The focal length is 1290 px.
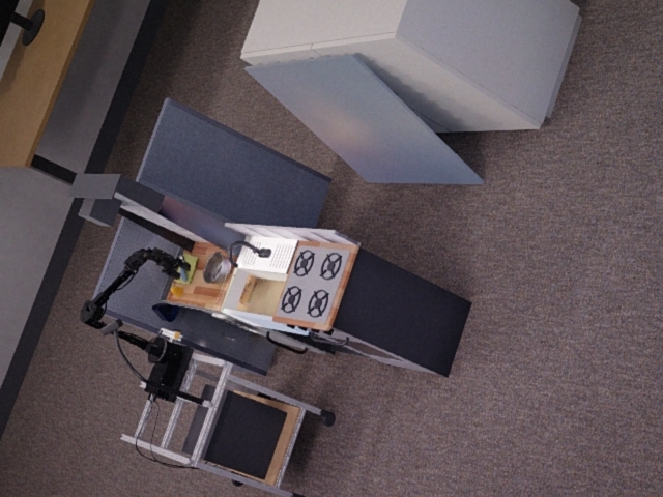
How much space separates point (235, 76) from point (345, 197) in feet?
4.479

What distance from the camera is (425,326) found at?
4.175 metres

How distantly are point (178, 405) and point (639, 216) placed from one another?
5.604ft

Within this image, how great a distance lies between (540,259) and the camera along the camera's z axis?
4118 millimetres

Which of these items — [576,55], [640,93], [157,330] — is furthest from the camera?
[157,330]

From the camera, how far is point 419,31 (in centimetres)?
396.1

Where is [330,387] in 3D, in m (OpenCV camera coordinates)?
(-0.002, 0.509, 4.707)

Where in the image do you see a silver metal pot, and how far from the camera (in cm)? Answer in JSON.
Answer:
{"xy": [214, 271], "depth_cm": 457.4}

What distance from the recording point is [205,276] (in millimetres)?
4546

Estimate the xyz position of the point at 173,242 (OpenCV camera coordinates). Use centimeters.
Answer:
(-57.9, -2.1, 472.8)

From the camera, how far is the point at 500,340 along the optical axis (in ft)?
13.513

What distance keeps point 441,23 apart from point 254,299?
1.186m

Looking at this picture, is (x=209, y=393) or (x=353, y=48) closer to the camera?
(x=353, y=48)

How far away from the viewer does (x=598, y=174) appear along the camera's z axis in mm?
4060

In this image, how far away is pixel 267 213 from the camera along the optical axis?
199.04 inches

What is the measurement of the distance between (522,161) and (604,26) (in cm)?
52.0

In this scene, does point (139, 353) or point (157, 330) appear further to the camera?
point (139, 353)

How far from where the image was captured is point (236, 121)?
601.4cm
